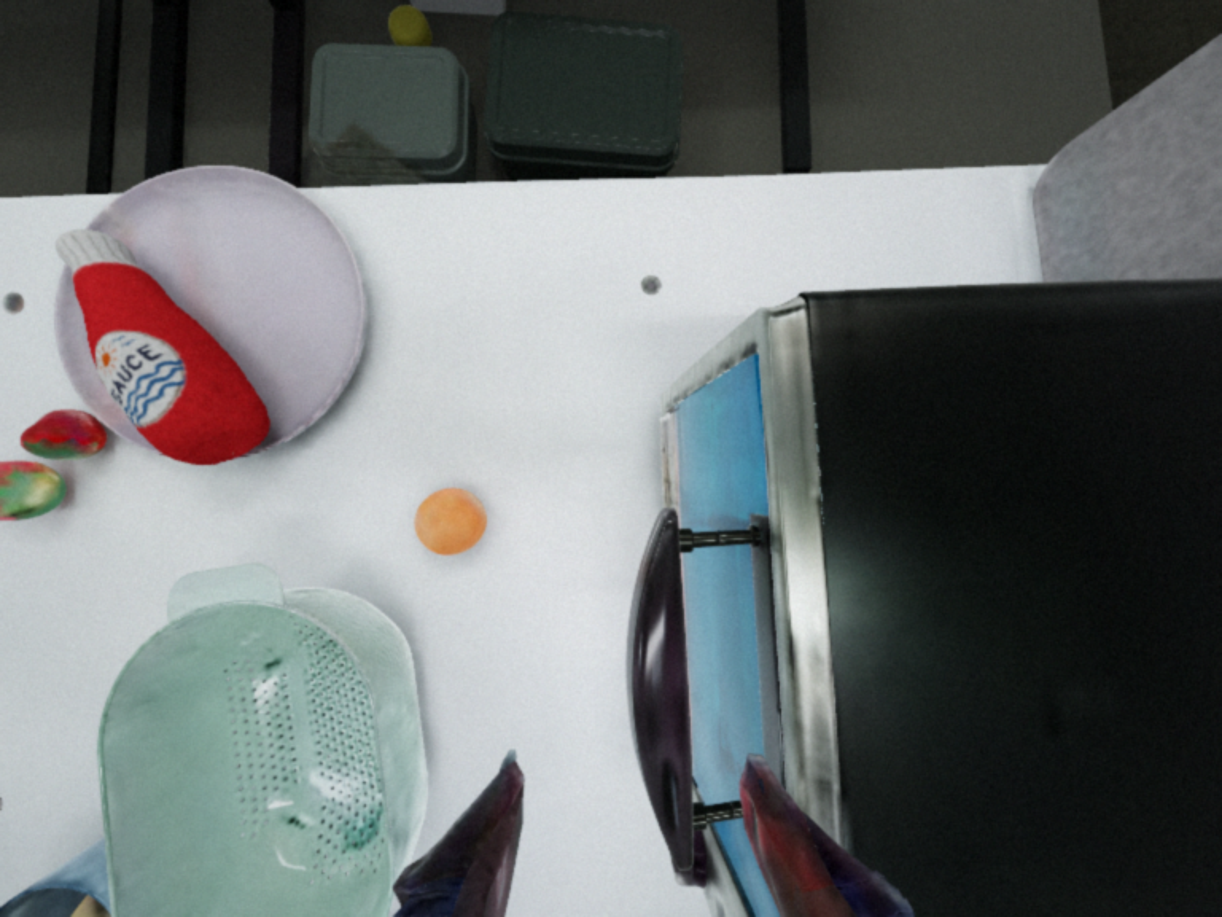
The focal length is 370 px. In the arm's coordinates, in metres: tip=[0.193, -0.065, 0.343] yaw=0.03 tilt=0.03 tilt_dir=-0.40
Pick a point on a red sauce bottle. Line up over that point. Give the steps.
Red sauce bottle: at (204, 394)
Going straight down, the gripper lands at: (611, 564)
Offset right in the image ≈ -0.309 m
Offset up in the image ≈ 0.143 m
Image right, in the arm's axes = (cos(yaw), sin(yaw)) = (cos(0.03), sin(0.03)) = (1.000, 0.030)
Image up, in the arm's axes = (-sin(yaw), cos(yaw)) = (-0.030, 1.000)
Move = offset right × image right + offset up × image up = -0.309 × (1.000, 0.030) + 0.143 × (-0.030, 1.000) = (-0.313, 0.134) m
New position = tip + move = (0.193, -0.065) + (-0.313, 0.134) = (-0.120, 0.069) m
Length of the move = √((-0.313)² + 0.134²) = 0.340 m
Lined up already (within 0.02 m)? 0.340 ≥ 0.02, so no
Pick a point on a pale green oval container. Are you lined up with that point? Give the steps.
Pale green oval container: at (175, 674)
Going straight down, the gripper lands at: (611, 564)
Offset right in the image ≈ -0.325 m
Offset up in the image ≈ -0.065 m
Image right, in the arm's axes = (cos(yaw), sin(yaw)) = (cos(0.03), sin(0.03)) = (1.000, 0.030)
Image up, in the arm's axes = (-sin(yaw), cos(yaw)) = (-0.030, 1.000)
Move = offset right × image right + offset up × image up = -0.325 × (1.000, 0.030) + (-0.065) × (-0.030, 1.000) = (-0.323, -0.075) m
New position = tip + move = (0.193, -0.065) + (-0.323, -0.075) = (-0.130, -0.140) m
Length of the move = √((-0.323)² + (-0.075)²) = 0.332 m
Lined up (within 0.02 m)? 0.332 ≥ 0.02, so no
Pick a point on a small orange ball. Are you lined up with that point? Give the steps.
Small orange ball: at (467, 524)
Going straight down, the gripper lands at: (611, 564)
Offset right in the image ≈ -0.123 m
Offset up in the image ≈ 0.042 m
Image right, in the arm's axes = (cos(yaw), sin(yaw)) = (cos(0.03), sin(0.03)) = (1.000, 0.030)
Image up, in the arm's axes = (-sin(yaw), cos(yaw)) = (-0.030, 1.000)
Move = offset right × image right + offset up × image up = -0.123 × (1.000, 0.030) + 0.042 × (-0.030, 1.000) = (-0.124, 0.038) m
New position = tip + move = (0.193, -0.065) + (-0.124, 0.038) = (0.069, -0.027) m
Length of the move = √((-0.124)² + 0.038²) = 0.130 m
Lined up (within 0.02 m)? 0.130 ≥ 0.02, so no
